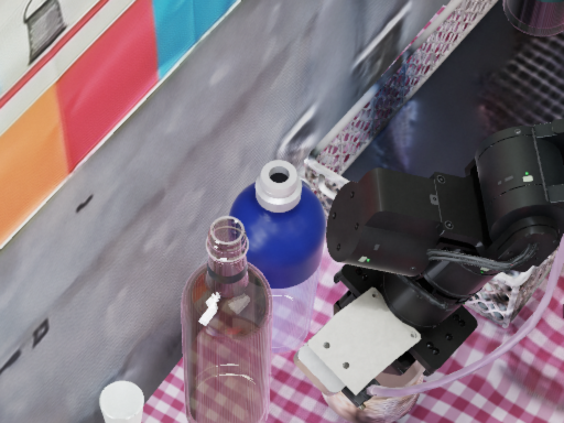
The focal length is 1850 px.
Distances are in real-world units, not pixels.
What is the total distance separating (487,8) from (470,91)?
105 millimetres

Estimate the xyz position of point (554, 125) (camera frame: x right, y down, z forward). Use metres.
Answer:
(0.183, -0.058, 1.244)

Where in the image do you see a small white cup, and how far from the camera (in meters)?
(117, 409), 1.621 meters

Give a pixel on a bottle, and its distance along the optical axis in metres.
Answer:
(221, 308), 1.446 metres

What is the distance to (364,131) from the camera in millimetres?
1714

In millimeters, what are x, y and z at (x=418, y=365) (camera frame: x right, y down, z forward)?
(121, 136, 1640)

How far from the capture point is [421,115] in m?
1.760

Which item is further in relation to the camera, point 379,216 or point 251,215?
point 251,215

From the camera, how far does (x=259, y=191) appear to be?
58.78 inches

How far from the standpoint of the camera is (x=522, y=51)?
5.932 ft

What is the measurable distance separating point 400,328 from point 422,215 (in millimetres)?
130

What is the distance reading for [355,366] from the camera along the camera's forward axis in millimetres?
1323

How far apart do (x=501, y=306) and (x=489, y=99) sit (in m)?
0.232

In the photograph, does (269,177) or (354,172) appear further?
(354,172)

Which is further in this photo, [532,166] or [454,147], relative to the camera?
[454,147]

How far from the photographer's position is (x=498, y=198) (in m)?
1.227

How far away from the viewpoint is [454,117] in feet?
5.772

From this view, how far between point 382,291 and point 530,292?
0.334 meters

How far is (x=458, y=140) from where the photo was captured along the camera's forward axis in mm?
1744
